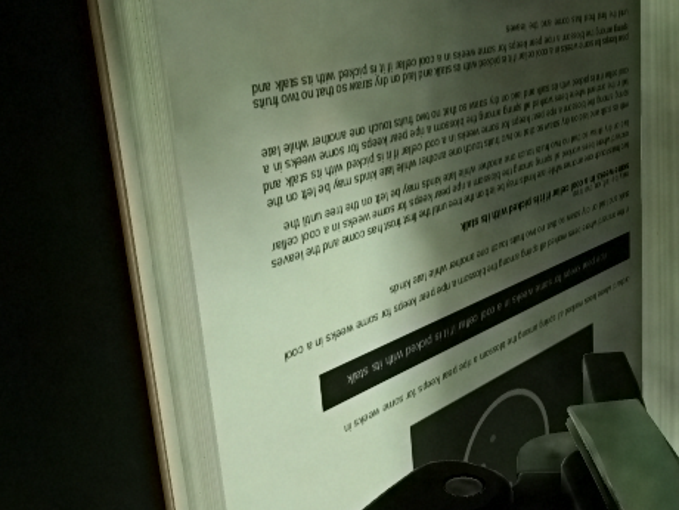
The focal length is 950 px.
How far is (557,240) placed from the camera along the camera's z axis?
0.273 m

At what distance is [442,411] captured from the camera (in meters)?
0.250

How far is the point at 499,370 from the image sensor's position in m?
0.264

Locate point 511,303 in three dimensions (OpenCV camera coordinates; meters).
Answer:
(0.048, 0.014, 0.263)

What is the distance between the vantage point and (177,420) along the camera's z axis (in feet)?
0.726

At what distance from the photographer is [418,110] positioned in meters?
0.226

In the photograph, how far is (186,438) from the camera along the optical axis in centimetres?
21.9

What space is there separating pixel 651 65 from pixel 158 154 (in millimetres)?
104

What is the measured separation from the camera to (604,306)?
0.974 feet

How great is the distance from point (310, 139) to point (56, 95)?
5.0cm

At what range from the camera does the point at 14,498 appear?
0.206 m

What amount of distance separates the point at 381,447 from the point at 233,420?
47mm

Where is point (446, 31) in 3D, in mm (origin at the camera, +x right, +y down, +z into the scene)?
(26, -54, 228)

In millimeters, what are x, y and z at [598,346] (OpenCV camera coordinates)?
(83, 30, 298)

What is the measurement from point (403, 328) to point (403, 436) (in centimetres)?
2.8

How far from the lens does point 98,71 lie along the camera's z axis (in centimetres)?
19.9
